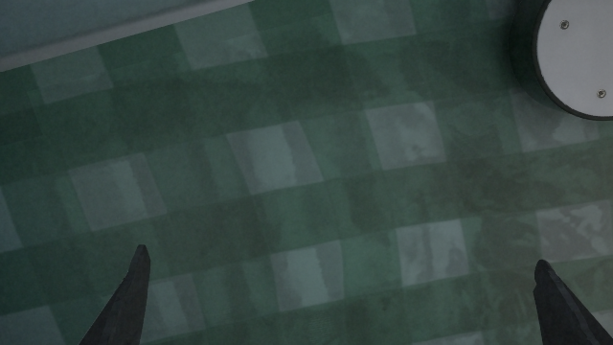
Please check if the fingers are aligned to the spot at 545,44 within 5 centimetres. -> No
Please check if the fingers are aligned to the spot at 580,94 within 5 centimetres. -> No
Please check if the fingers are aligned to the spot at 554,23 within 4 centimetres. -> No
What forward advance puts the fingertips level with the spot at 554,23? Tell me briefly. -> The spot at 554,23 is 11.6 centimetres ahead.
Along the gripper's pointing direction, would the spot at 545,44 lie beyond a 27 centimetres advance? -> No
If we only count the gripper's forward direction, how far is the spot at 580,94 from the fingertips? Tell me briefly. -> Close to 10.5 centimetres.
